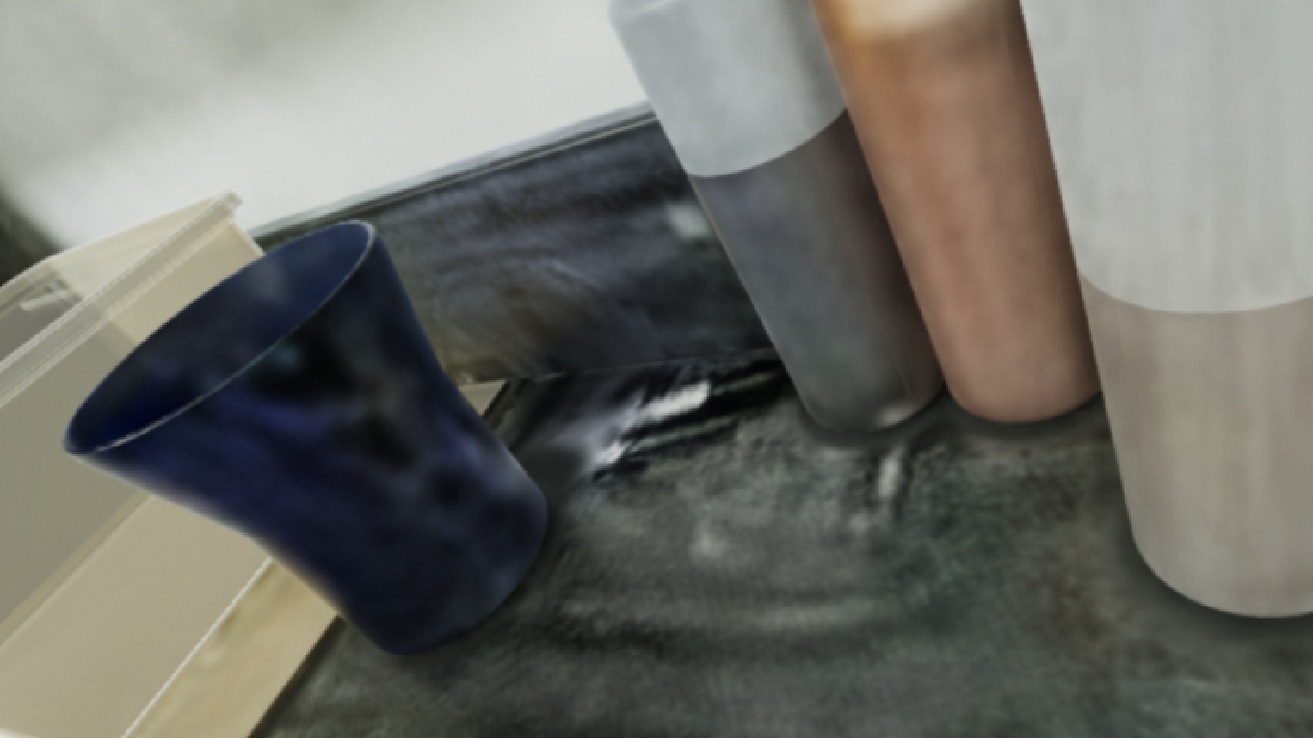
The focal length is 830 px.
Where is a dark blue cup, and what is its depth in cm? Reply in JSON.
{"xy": [372, 432], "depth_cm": 22.4}
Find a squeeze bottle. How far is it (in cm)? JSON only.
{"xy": [1186, 215], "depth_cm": 11.2}
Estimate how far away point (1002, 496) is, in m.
0.22
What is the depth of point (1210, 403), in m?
0.13
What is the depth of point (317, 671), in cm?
28.5
